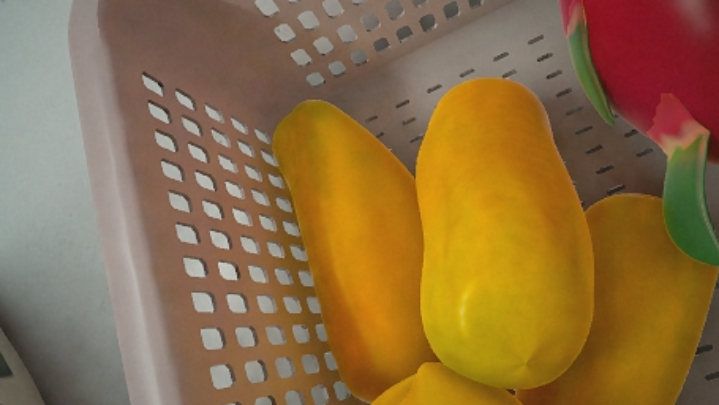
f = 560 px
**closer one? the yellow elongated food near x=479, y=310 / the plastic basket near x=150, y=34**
yellow elongated food

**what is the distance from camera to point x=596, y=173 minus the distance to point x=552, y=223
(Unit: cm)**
8.1

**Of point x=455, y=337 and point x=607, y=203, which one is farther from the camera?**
point x=607, y=203

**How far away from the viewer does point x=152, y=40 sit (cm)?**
18.9

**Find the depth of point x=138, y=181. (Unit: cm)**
15.4

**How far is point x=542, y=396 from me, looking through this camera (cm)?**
16.6

